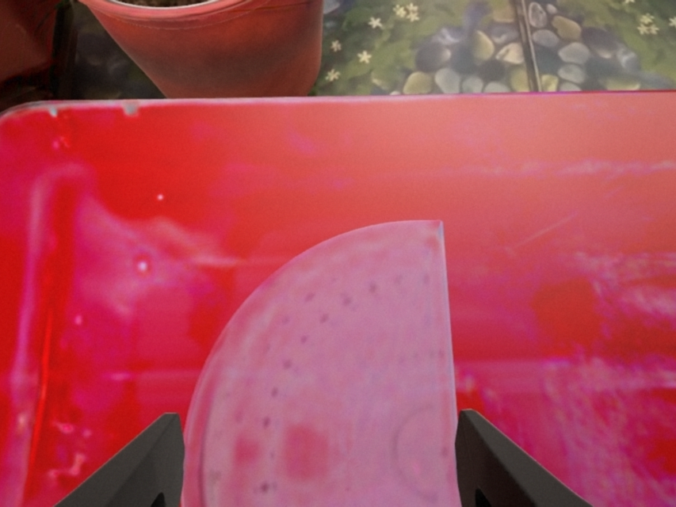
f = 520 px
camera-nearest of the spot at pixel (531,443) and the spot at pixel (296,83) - The spot at pixel (531,443)
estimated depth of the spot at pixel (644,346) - 19.1 cm
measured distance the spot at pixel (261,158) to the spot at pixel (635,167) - 15.1 cm
